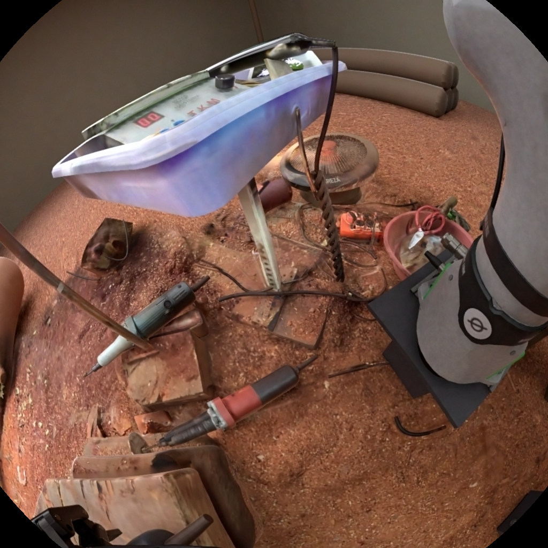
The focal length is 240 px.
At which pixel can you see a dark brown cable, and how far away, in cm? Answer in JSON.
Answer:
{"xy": [316, 165], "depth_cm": 30.5}

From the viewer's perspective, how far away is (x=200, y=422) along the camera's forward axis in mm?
367

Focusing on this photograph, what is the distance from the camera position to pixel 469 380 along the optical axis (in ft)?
0.679

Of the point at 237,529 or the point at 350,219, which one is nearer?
the point at 237,529

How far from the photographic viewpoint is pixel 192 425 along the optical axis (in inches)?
14.20

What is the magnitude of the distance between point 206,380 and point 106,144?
0.467 metres

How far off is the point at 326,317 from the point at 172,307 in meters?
0.364

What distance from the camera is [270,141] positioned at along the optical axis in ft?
0.607

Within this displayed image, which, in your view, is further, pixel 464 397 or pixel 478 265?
pixel 464 397

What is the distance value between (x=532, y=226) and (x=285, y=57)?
0.284 meters

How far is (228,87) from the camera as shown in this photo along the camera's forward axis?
7.76 inches

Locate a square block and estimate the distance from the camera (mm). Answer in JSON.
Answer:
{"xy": [180, 366], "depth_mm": 450}

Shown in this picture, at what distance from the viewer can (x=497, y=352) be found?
0.516ft

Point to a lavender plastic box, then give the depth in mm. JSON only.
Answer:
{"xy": [213, 168], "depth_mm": 140}

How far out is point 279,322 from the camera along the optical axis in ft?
1.835

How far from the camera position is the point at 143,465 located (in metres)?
0.212

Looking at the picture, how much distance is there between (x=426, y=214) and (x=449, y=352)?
21.54 inches

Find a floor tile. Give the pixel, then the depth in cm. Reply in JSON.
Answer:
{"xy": [305, 331], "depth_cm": 53.8}

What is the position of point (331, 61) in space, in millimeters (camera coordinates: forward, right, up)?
(234, 80, 298)

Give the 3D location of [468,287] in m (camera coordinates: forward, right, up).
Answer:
(0.167, 0.177, -0.012)

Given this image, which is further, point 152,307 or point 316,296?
point 316,296

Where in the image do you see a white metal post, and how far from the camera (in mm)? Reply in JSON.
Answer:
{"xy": [259, 233], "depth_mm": 439}
